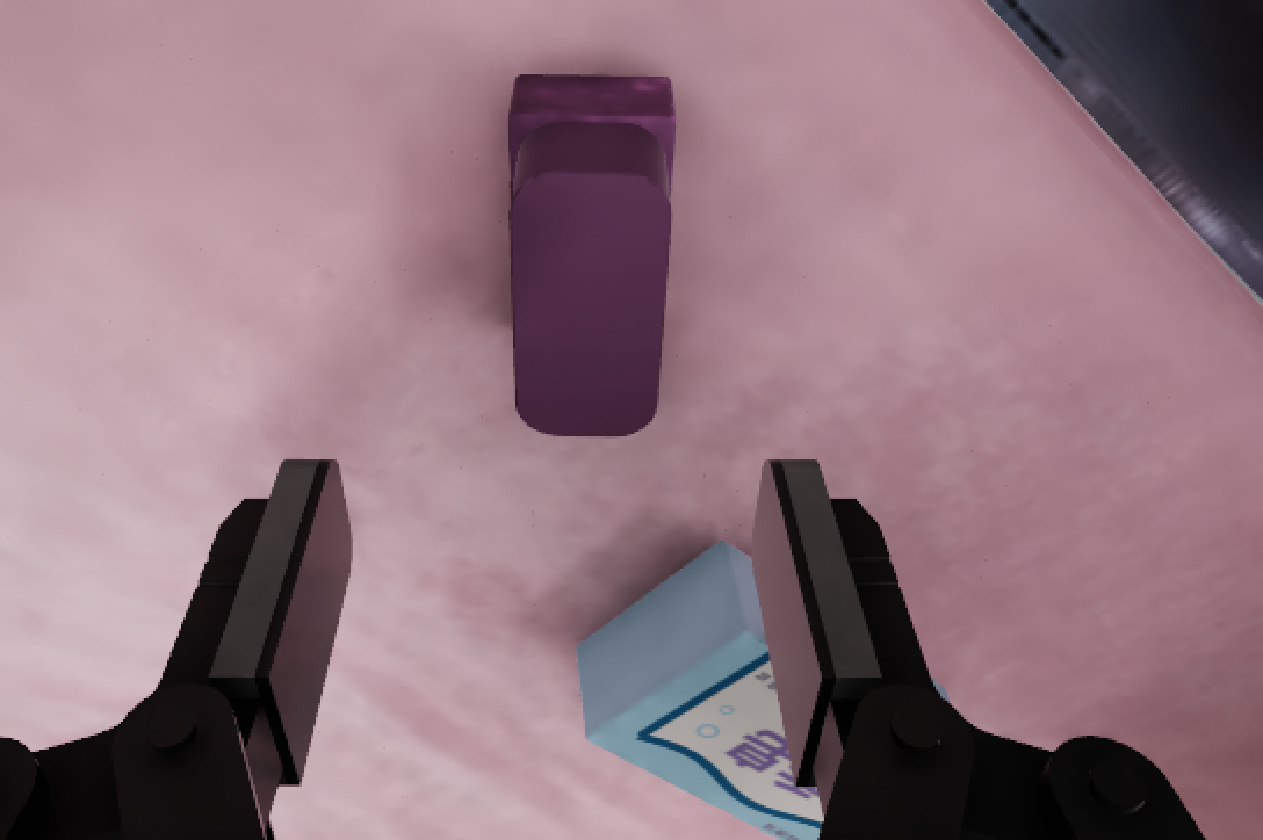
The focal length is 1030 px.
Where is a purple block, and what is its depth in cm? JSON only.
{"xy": [593, 251], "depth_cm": 18.3}
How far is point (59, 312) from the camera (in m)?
0.242
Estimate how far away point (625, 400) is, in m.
0.203
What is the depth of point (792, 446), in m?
0.261
